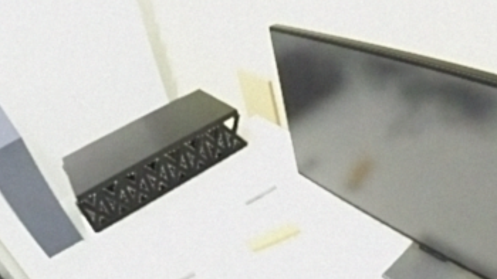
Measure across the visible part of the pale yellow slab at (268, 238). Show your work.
True size ≈ 10.9 cm
Opposite edges: (247, 247), (298, 226)
Size in pixels = sqrt((298 - 247)^2 + (247 - 226)^2) = 55 px
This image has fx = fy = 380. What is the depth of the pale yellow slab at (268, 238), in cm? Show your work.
Distance from the camera = focal length * true size / size in pixels = 380 * 10.9 / 55 = 75.3 cm
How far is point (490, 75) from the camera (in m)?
0.370
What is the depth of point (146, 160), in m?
0.825
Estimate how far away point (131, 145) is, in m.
0.881
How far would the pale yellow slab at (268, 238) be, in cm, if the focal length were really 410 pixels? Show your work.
Distance from the camera = focal length * true size / size in pixels = 410 * 10.9 / 55 = 81.3 cm
